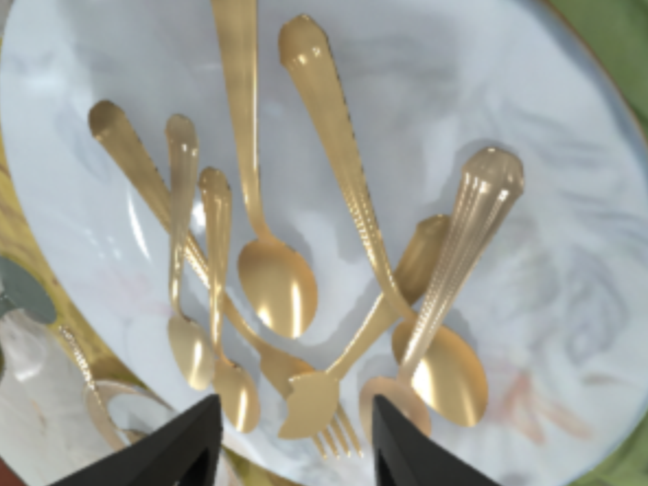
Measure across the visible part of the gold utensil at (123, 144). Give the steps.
Real size ≈ 4.5 cm
Opposite edges: (94, 106), (170, 204)
Size in the image = √((170 - 94)² + (204 - 106)²) = 124 px
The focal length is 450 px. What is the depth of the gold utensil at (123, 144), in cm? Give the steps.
Depth = focal length · real size / size in the image = 450 · 4.5 / 124 = 16.3 cm
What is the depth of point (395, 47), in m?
0.114
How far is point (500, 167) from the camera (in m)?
0.114
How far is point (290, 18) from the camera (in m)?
0.123
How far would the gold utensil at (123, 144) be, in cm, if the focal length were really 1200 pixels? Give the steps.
Depth = focal length · real size / size in the image = 1200 · 4.5 / 124 = 43.5 cm
